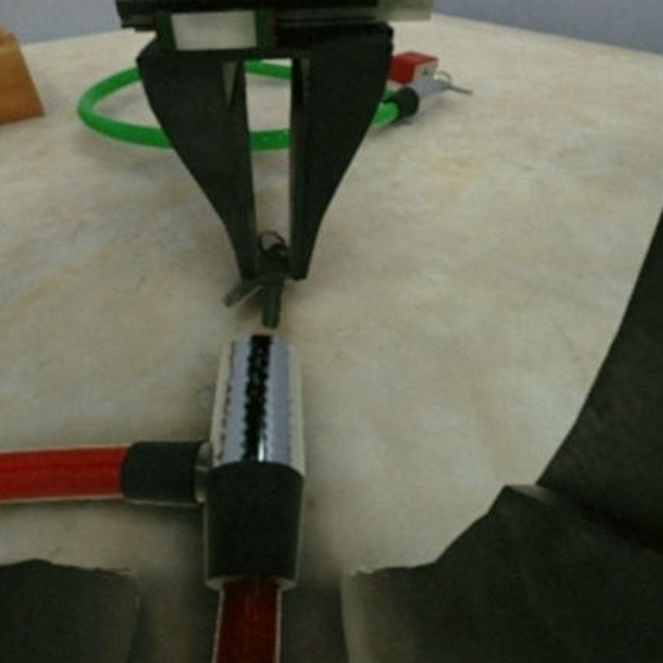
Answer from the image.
**Determine whether the keys seen at (x=277, y=275) is located at a distance greater than 7.6 cm from the camera. Yes or no?**
yes

**how far away is the red cable lock seen at (x=270, y=492) from the camera in this shot
No need to be exact. Answer in a sentence.**
It's 9 cm away.

**Based on this photo, what's the distance between the red cable lock seen at (x=270, y=492) and the green cable lock seen at (x=410, y=98)? No need to be exact. Answer in a sentence.**
I get 28 cm.

**How far off is the green cable lock seen at (x=410, y=98) from whoever took this picture? No need to be exact. Answer in a sentence.**
It's 27 cm away.

**How much distance lies between the spot at (x=361, y=629) and the keys seen at (x=277, y=275), point to point? No need to be exact. Answer in a sentence.**
It's about 11 cm.

**the camera and the spot at (x=350, y=586) less than 4 cm apart? Yes or no?**
no

